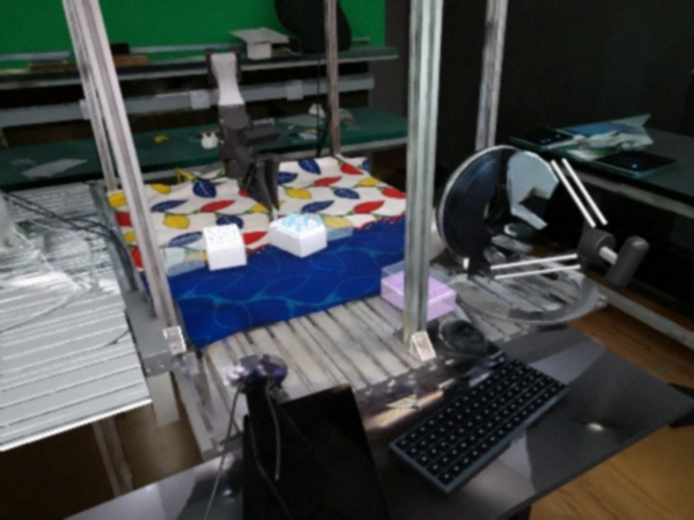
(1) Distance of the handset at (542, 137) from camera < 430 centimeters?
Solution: yep
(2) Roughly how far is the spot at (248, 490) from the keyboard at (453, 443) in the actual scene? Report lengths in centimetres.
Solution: around 27 centimeters
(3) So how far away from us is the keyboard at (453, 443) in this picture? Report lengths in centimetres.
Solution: around 70 centimeters
